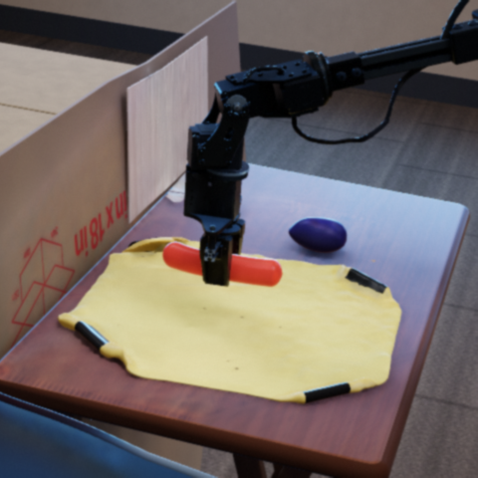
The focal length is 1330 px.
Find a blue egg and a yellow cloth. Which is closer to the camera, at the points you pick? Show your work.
Blue egg: at (315, 236), depth ≈ 141.4 cm
Yellow cloth: at (266, 330), depth ≈ 124.4 cm
Comparison: 124.4 < 141.4
Closer to the camera: yellow cloth
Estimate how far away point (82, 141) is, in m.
1.324
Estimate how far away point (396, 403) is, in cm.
113.8
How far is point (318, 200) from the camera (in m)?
1.583
